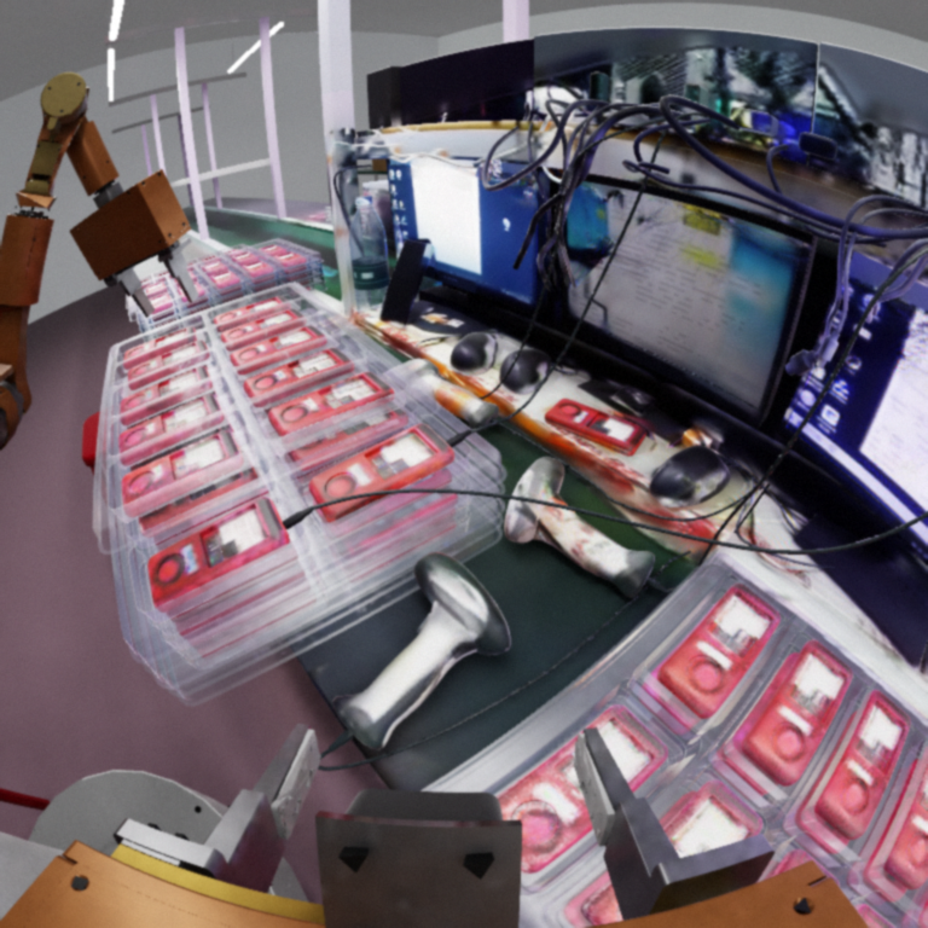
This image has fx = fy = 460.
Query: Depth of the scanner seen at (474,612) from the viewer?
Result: 30.2 centimeters
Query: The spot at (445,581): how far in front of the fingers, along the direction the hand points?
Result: 19.3 centimeters
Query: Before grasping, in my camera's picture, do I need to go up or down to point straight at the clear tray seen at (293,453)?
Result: up
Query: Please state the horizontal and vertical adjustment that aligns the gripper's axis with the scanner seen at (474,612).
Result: right: 1.3 centimeters and down: 2.1 centimeters
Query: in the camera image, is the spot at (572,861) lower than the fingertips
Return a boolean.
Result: true
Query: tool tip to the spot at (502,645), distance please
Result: 17.6 centimeters
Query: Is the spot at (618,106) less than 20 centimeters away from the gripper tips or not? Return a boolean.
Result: false
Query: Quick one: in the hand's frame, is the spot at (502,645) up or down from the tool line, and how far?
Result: down: 4.5 centimeters
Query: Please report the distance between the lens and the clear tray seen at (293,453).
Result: 34.5 centimeters
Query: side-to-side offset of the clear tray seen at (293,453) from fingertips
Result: left: 12.8 centimeters
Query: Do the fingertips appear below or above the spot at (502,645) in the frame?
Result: below
